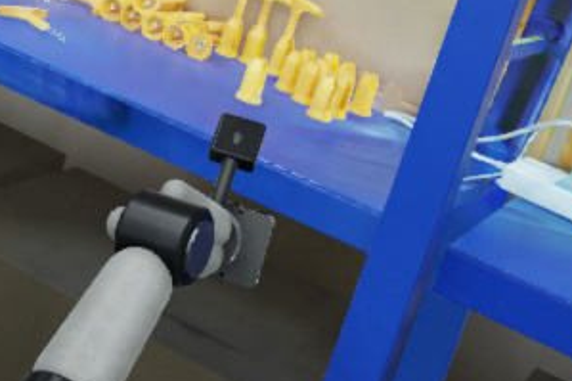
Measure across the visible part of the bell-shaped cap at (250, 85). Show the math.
Actual size ≈ 5.7 cm
Edge pixels: (247, 102), (256, 57)
Size in pixels = sqrt((256 - 247)^2 + (102 - 57)^2) = 46 px
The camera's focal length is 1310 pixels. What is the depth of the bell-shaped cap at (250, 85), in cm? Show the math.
Distance = focal length * actual size / size in pixels = 1310 * 5.7 / 46 = 162.3 cm
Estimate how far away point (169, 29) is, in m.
1.79
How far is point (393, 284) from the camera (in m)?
1.32
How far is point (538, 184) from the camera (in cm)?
157.2
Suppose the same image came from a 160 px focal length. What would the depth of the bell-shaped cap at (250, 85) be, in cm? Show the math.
Distance = focal length * actual size / size in pixels = 160 * 5.7 / 46 = 19.8 cm
